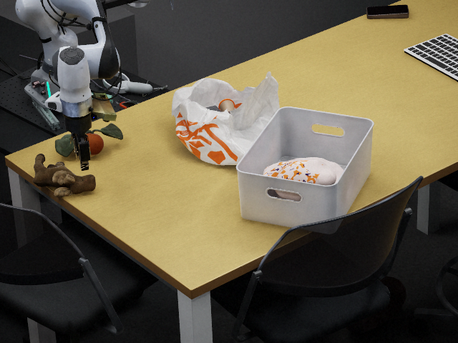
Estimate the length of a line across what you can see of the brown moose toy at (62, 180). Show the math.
Real size ≈ 17.7 cm
Endpoints: (33, 168), (87, 191)
Apparent size = √((87 - 33)² + (191 - 168)²) = 59 px
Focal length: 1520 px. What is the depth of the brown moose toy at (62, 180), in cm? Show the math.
Distance = focal length · real size / apparent size = 1520 · 17.7 / 59 = 456.0 cm
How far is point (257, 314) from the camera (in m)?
4.29
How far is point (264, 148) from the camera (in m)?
4.32
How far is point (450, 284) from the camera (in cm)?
564.0
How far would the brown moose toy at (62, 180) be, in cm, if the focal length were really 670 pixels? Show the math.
Distance = focal length · real size / apparent size = 670 · 17.7 / 59 = 201.0 cm
